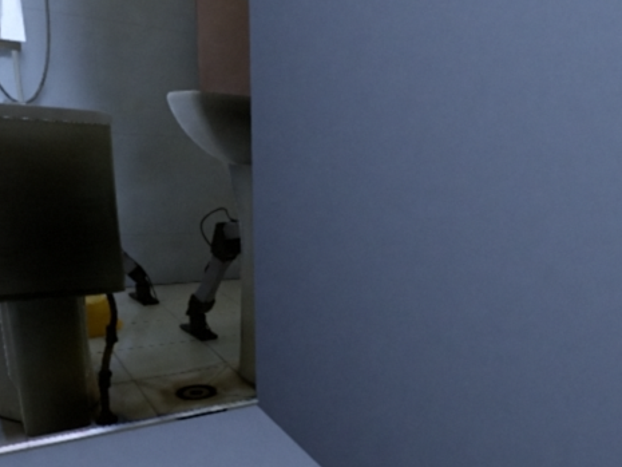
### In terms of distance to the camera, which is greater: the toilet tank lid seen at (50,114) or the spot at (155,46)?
The spot at (155,46).

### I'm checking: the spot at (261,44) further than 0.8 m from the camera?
Yes.

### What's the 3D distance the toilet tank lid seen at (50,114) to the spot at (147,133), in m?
1.57 m.

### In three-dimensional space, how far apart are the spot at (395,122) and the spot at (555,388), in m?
0.54 m.

